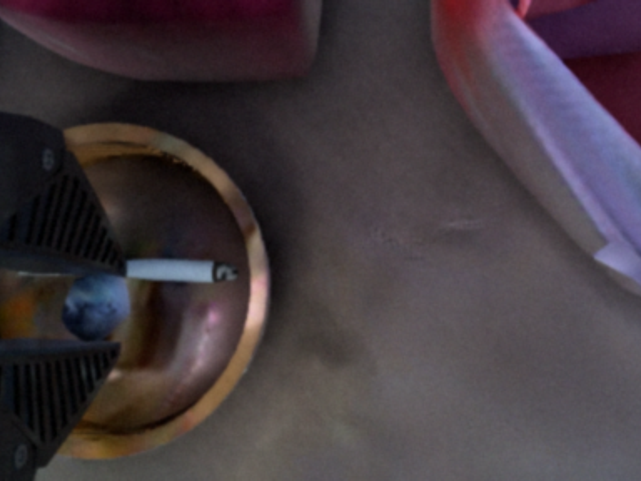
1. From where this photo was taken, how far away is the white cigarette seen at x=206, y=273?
Somewhere near 23.1 centimetres.
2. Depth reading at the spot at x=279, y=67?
It's roughly 23.4 centimetres from the lens.
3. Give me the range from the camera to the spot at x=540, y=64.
15.4 centimetres from the camera.
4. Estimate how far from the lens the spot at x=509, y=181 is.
Depth: 23.5 centimetres.
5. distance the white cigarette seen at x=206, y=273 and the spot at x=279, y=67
Approximately 6.8 centimetres.
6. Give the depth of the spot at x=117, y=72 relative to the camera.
Roughly 24.9 centimetres.
